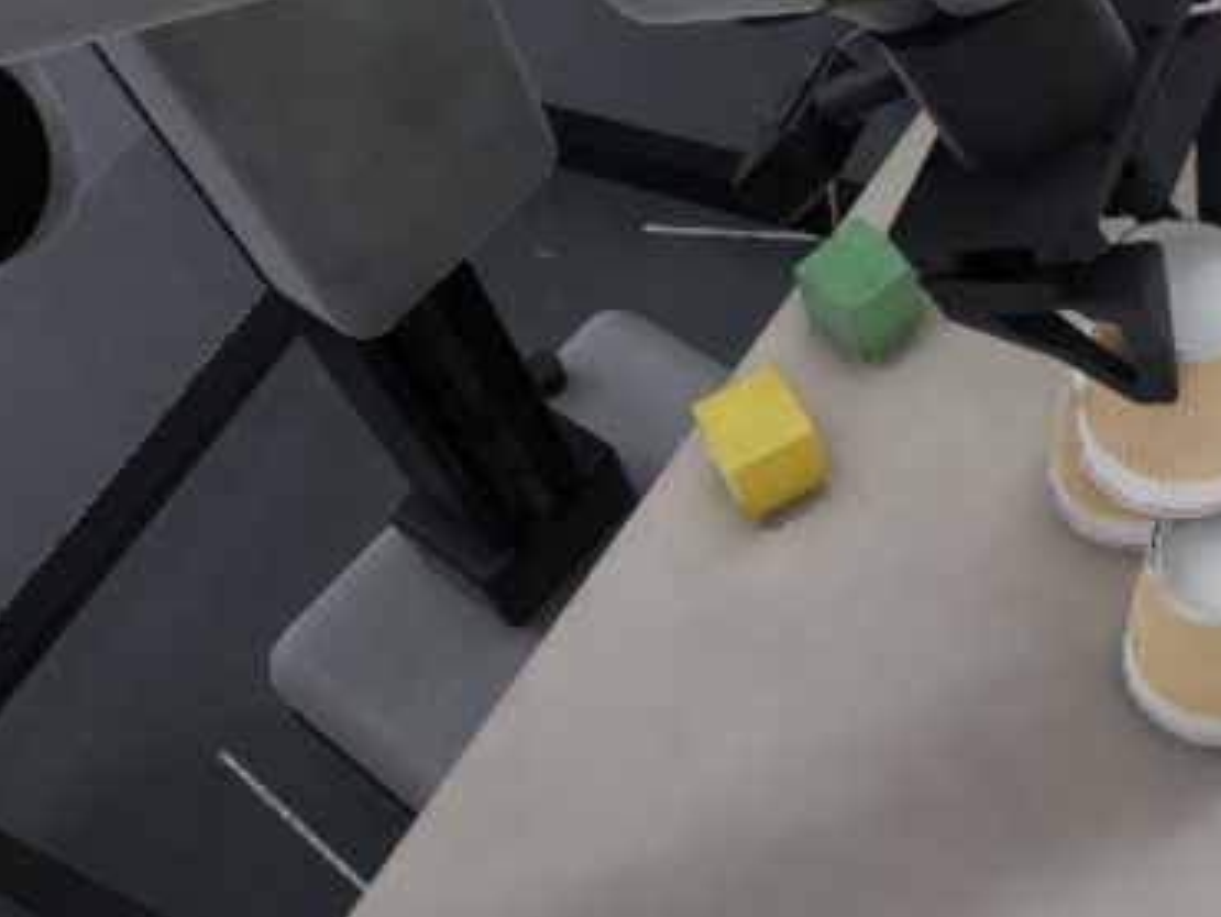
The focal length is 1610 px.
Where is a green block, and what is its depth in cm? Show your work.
Position in the image: (849, 308)
Opposite edges: (820, 247), (898, 335)
Size in the image = sqrt((898 - 820)^2 + (335 - 247)^2) = 118 px
Actual size ≈ 5.2 cm
Depth = focal length * actual size / size in the image = 1610 * 5.2 / 118 = 70.9 cm
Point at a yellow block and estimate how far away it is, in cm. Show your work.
Position in the image: (740, 423)
Opposite edges: (732, 383), (790, 497)
Size in the image = sqrt((790 - 732)^2 + (497 - 383)^2) = 128 px
Actual size ≈ 5.3 cm
Depth = focal length * actual size / size in the image = 1610 * 5.3 / 128 = 66.7 cm
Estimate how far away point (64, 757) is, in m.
1.572
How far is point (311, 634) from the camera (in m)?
1.380
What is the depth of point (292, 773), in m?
1.523
